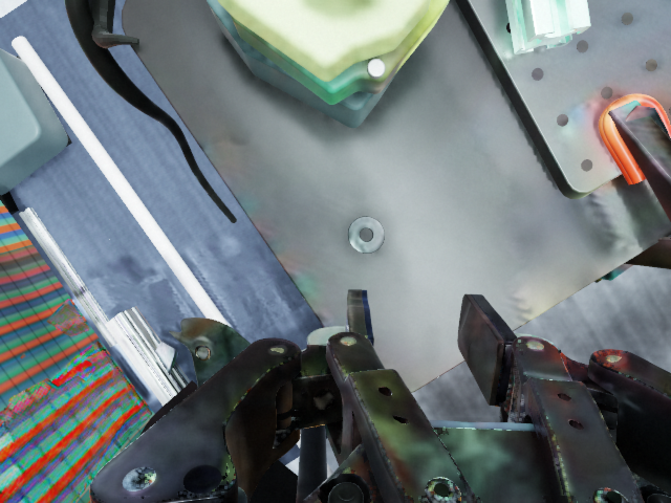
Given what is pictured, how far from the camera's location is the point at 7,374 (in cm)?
67.8

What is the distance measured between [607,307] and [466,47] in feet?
3.605

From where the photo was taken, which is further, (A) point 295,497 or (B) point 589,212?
(A) point 295,497

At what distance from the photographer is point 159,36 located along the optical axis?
0.746 ft

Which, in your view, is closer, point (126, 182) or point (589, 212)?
point (589, 212)

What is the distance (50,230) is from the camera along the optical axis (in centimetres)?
105.7

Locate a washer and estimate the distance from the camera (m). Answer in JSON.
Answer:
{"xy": [366, 247], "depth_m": 0.237}

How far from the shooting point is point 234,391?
0.325 feet

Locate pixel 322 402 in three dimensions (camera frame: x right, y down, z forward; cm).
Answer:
(-0.3, 4.0, 12.3)

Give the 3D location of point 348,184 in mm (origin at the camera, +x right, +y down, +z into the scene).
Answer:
(7, -34, 237)

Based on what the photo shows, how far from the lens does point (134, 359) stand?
39.84 inches

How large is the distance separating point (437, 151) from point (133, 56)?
102.1 cm

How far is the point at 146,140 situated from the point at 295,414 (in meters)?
1.063

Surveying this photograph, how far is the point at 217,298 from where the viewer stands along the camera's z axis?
1.084m

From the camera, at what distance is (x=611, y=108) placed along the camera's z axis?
0.715 ft

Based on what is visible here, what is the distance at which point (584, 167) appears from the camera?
228mm

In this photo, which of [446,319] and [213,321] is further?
[213,321]

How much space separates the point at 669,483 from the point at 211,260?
104.1 cm
